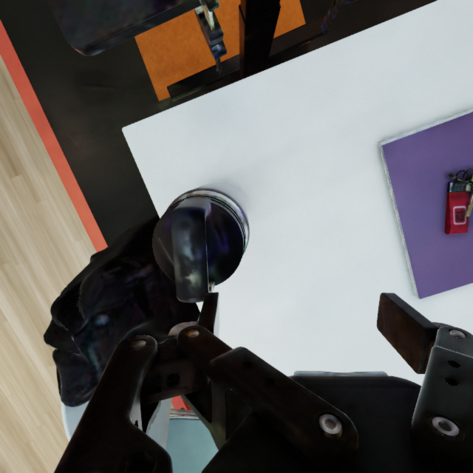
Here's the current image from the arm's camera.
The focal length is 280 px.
The keys at (454, 225) sits 432 mm from the camera.
To line the gripper up with pixel (424, 214), it should move 266 mm right and 4 mm up.
I need to move sideways to line up with the keys at (454, 225), and the move is 305 mm right.
I need to move sideways to line up with pixel (231, 230), and the move is 37 mm left.
To bring the tool in line with pixel (186, 162), nudge it left.
